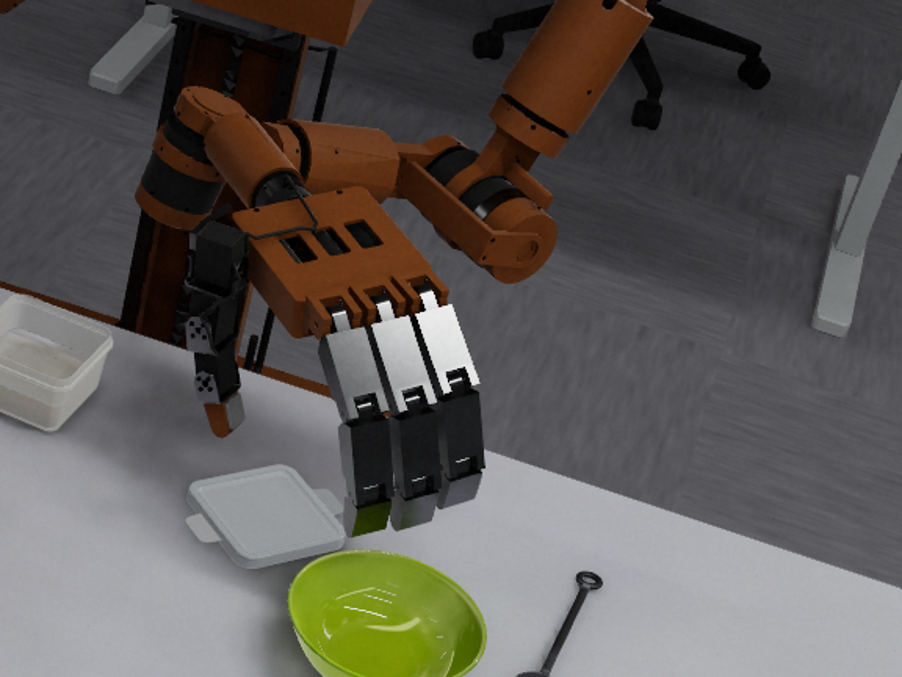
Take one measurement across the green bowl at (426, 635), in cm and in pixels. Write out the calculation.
Real size ~ 15.0 cm
Edges: (288, 613), (480, 613)
Size in pixels = 480 - 288 = 192 px
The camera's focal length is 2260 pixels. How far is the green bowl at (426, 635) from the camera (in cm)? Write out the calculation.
Distance = focal length * real size / size in pixels = 2260 * 15.0 / 192 = 176.6 cm
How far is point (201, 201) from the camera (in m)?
1.91
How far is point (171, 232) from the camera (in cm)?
259.2
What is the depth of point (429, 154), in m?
2.07
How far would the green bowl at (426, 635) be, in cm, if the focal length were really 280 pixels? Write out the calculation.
Distance = focal length * real size / size in pixels = 280 * 15.0 / 192 = 21.9 cm
